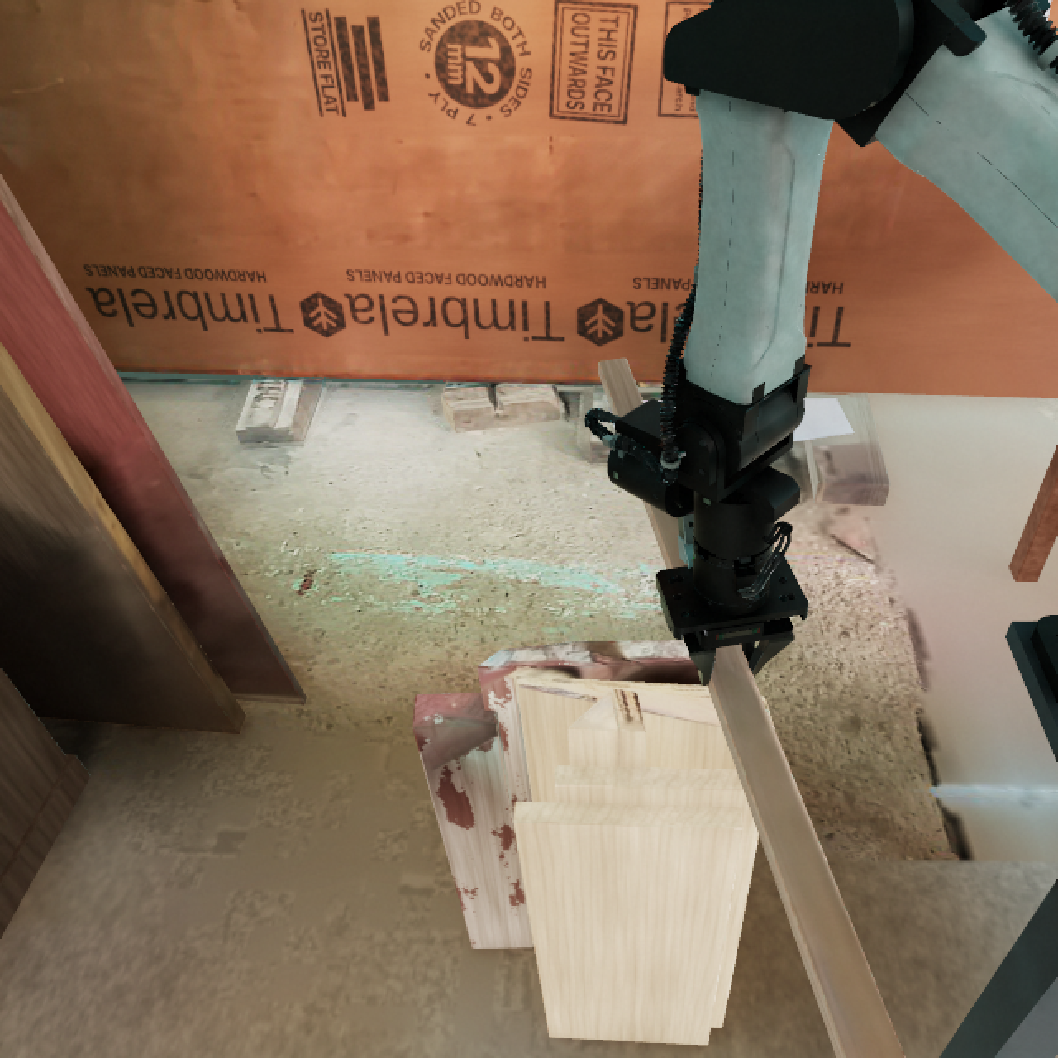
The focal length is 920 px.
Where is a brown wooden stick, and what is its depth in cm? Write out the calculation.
Position in the image: (802, 867)
Edge pixels: (770, 869), (821, 848)
Size in the image = sqrt((821 - 770)^2 + (869 - 848)^2) = 55 px
Physical size: about 3.7 cm
Distance = focal length * physical size / size in the image = 920 * 3.7 / 55 = 61.9 cm
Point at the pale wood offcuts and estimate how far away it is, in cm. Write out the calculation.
Position in the image: (640, 888)
Edge pixels: (519, 859), (753, 862)
Size in the image = sqrt((753 - 519)^2 + (862 - 859)^2) = 234 px
Physical size: about 21.3 cm
Distance = focal length * physical size / size in the image = 920 * 21.3 / 234 = 83.7 cm
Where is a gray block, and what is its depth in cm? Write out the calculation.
Position in the image: (281, 415)
Edge pixels: (243, 410), (317, 412)
Size in the image = sqrt((317 - 243)^2 + (412 - 410)^2) = 74 px
Physical size: about 16.5 cm
Distance = focal length * physical size / size in the image = 920 * 16.5 / 74 = 205.1 cm
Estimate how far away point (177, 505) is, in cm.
111.8
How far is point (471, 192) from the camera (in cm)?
178.4
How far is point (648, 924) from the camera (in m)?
0.890
